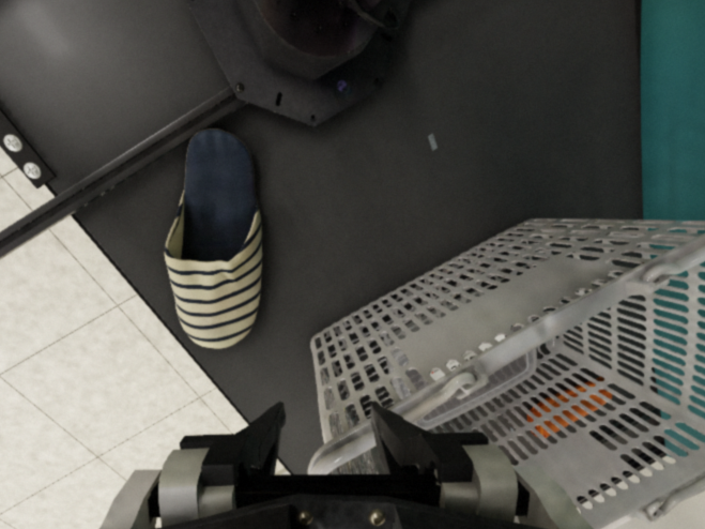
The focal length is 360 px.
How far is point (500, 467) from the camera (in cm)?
12.2
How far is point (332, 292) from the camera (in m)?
0.50
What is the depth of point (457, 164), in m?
0.47
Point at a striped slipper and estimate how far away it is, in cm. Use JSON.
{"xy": [225, 312], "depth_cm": 42.8}
